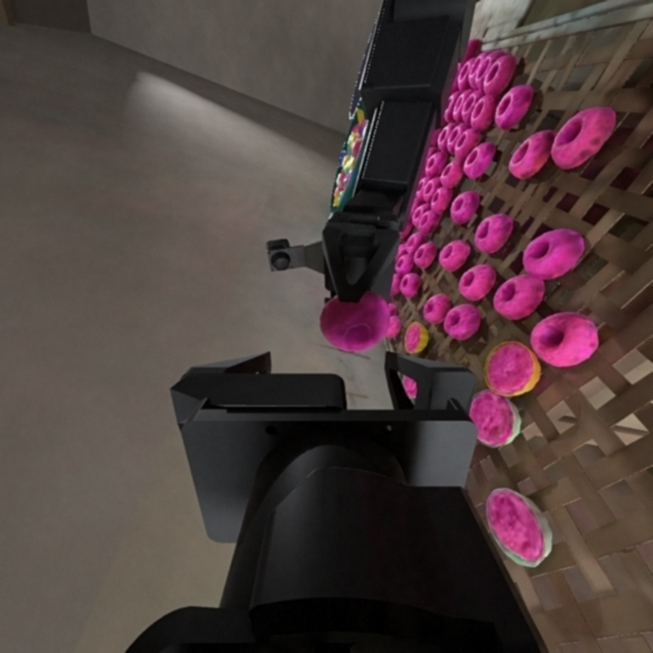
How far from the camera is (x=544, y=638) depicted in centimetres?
25.6

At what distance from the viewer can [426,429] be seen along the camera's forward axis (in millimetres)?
92

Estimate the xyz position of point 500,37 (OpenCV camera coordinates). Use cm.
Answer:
(33.4, -55.4, 51.9)

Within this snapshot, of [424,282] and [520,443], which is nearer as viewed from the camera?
[520,443]

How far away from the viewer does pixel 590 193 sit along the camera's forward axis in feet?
0.968

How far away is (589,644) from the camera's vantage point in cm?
22.5

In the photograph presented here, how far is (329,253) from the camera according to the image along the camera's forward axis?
8.69 inches

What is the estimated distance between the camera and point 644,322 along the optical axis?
23.1 centimetres

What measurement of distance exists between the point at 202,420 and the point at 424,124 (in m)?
0.405

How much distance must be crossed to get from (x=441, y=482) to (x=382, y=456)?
0.104 ft

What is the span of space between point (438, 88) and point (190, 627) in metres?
0.461

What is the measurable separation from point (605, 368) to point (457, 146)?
0.506 meters

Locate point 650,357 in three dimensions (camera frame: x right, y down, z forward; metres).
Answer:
(0.268, 0.026, 0.224)

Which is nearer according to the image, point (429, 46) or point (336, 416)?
point (336, 416)

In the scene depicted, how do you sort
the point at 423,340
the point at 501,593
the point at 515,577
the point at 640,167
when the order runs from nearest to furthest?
the point at 501,593 < the point at 640,167 < the point at 515,577 < the point at 423,340

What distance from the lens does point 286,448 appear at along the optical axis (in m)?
0.090

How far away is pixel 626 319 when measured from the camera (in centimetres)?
24.3
